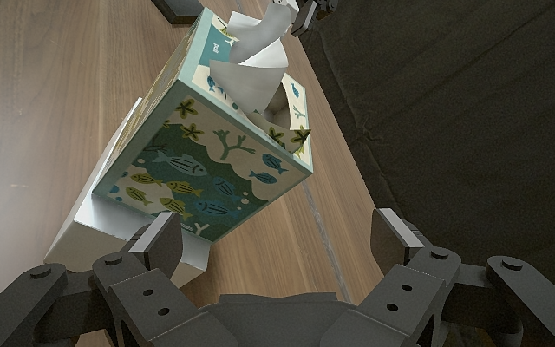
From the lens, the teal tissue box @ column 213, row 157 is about 9 inches away.
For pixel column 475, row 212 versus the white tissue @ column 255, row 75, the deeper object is pixel column 475, row 212.
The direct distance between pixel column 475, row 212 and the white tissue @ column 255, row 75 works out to 24 inches.
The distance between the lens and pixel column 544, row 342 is 3 inches.
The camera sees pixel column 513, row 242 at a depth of 24 inches.
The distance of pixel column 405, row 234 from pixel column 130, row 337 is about 4 inches.
